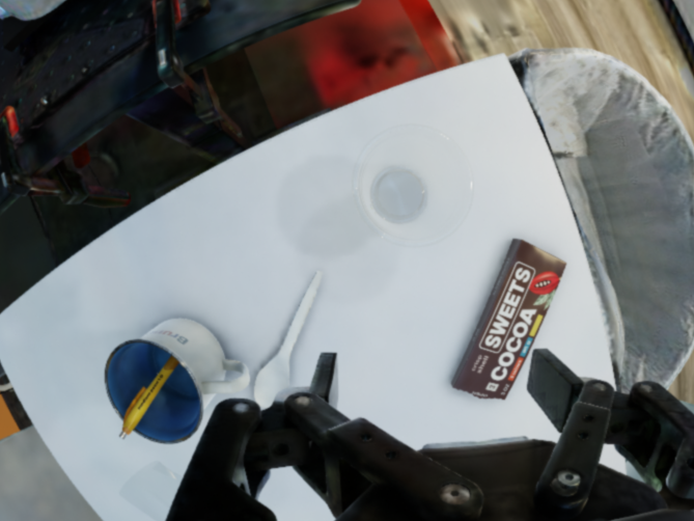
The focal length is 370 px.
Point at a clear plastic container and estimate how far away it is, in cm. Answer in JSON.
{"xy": [417, 200], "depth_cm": 34.4}
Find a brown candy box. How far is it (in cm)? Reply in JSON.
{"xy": [530, 283], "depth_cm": 35.2}
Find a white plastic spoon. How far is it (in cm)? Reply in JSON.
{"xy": [267, 378], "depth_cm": 34.5}
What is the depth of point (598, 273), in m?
0.398
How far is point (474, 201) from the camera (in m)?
0.359
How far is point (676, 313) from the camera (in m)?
0.497
